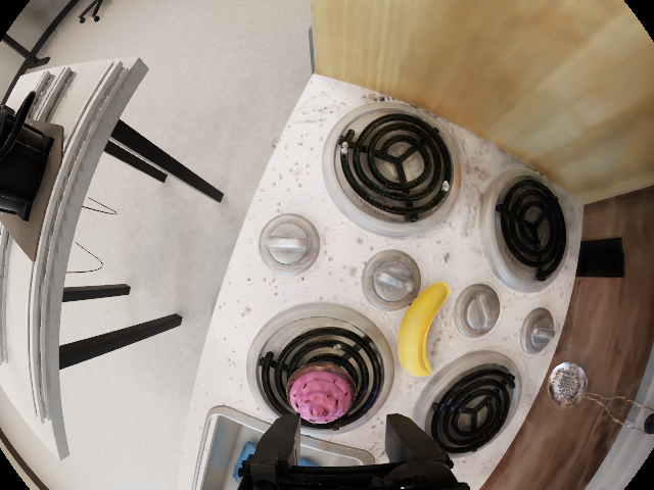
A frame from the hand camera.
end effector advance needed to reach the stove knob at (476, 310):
8 centimeters
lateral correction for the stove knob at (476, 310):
right
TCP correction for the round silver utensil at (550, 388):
24 centimeters to the right, 4 centimeters down
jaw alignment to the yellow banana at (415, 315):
6 centimeters to the right, 6 centimeters up
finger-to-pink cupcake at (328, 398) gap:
3 centimeters
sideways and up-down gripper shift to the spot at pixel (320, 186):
2 centimeters to the left, 17 centimeters up
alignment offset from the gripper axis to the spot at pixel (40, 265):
28 centimeters to the left, 9 centimeters up
